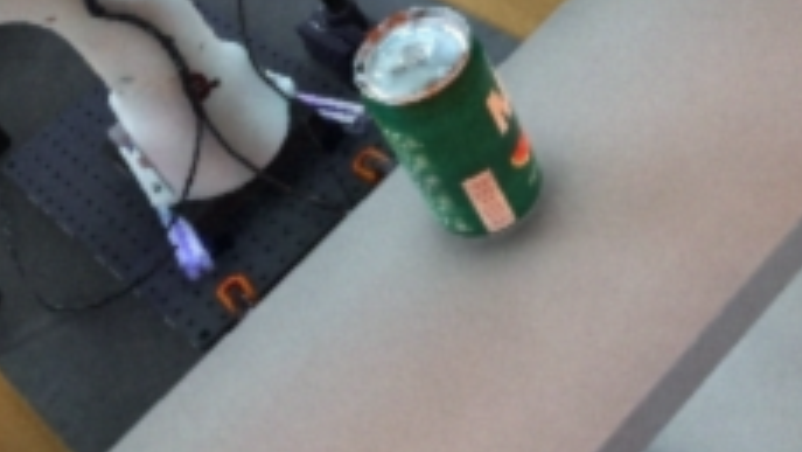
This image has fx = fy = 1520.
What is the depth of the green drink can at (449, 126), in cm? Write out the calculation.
Actual span ≈ 11.1 cm
Edge pixels: (395, 17), (503, 234)
Span in the image = √((503 - 395)² + (234 - 17)²) = 242 px
Distance = focal length · actual span / span in the image = 1520 · 11.1 / 242 = 69.7 cm
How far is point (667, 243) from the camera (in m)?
0.678
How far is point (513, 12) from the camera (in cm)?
301.6
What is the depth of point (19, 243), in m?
1.651
